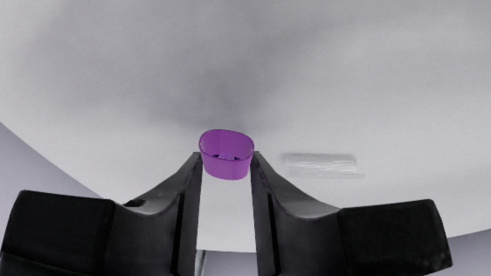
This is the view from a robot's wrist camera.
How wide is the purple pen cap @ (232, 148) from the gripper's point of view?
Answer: Approximately 25 millimeters.
